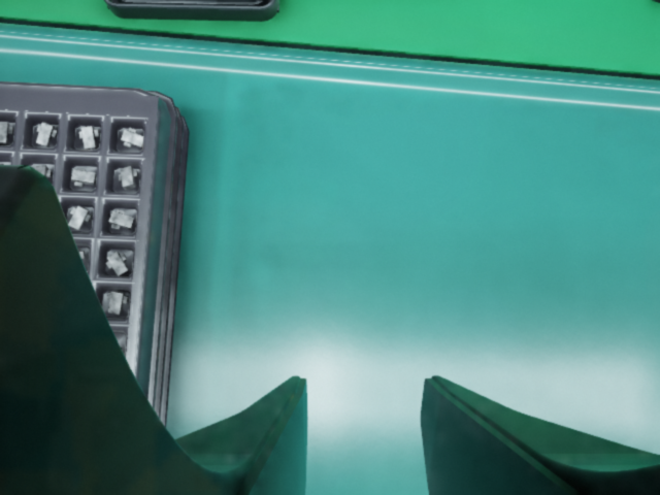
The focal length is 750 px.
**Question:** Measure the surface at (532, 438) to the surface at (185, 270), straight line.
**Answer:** My estimate is 22.0 centimetres.

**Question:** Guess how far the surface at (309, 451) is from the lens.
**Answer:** The camera is 27.5 centimetres from the surface at (309, 451).

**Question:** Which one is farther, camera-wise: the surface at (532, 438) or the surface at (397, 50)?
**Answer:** The farther one is the surface at (397, 50).

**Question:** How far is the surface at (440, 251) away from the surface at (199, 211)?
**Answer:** About 9.3 centimetres apart.

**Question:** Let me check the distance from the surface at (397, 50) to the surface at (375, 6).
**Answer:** Just about 2.1 centimetres.

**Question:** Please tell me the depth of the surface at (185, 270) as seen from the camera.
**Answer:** That's 28.4 centimetres.

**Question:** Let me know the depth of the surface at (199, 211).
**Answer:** 28.7 centimetres, roughly.

